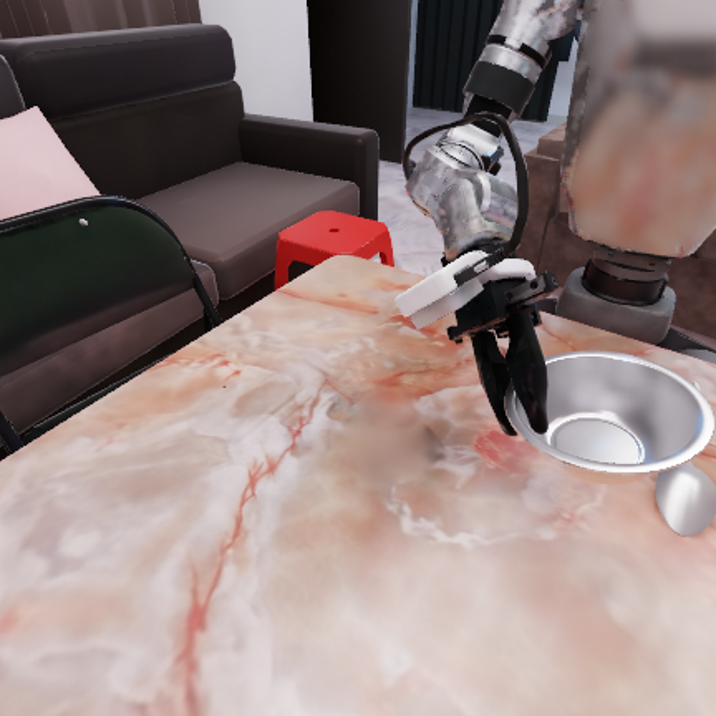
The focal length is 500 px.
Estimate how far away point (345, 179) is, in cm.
216.2
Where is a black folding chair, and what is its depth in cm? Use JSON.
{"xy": [123, 247], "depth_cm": 94.7}
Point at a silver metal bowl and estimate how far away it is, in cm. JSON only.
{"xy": [602, 433], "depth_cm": 37.0}
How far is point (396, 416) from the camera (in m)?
0.47
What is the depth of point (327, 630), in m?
0.31
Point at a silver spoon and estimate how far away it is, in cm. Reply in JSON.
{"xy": [686, 486], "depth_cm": 38.6}
